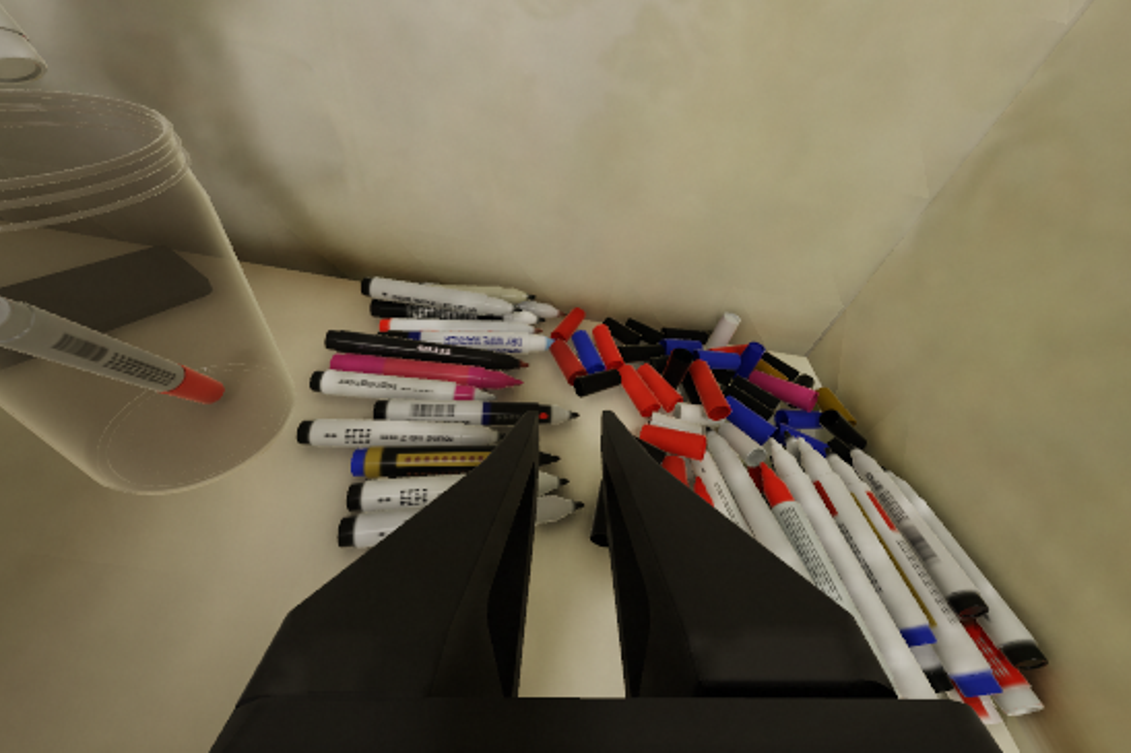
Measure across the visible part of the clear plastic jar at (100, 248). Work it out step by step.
Real size ≈ 17.9 cm
Edge pixels: (100, 96), (100, 484)
Size in pixels = 484 − 96 = 388 px
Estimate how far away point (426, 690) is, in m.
0.037
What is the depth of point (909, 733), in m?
0.034
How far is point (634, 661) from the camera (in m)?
0.081
